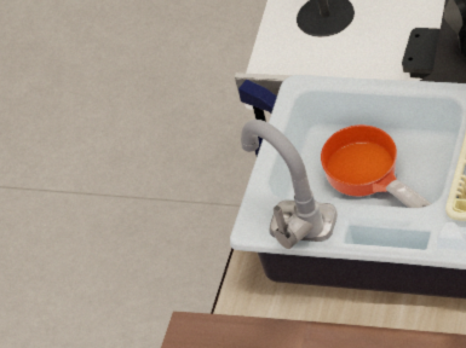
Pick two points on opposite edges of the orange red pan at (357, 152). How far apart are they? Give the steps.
Real size ≈ 7.3 cm
Edges: (341, 193), (395, 160)
Apparent size = √((395 − 341)² + (193 − 160)²) = 63 px
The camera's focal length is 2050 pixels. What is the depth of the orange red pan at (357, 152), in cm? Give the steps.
Distance = focal length × real size ÷ apparent size = 2050 × 7.3 ÷ 63 = 237.5 cm
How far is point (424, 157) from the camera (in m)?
2.422
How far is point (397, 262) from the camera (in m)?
2.274
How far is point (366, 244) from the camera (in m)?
2.327
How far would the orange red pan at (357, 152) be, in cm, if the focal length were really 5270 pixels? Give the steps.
Distance = focal length × real size ÷ apparent size = 5270 × 7.3 ÷ 63 = 610.7 cm
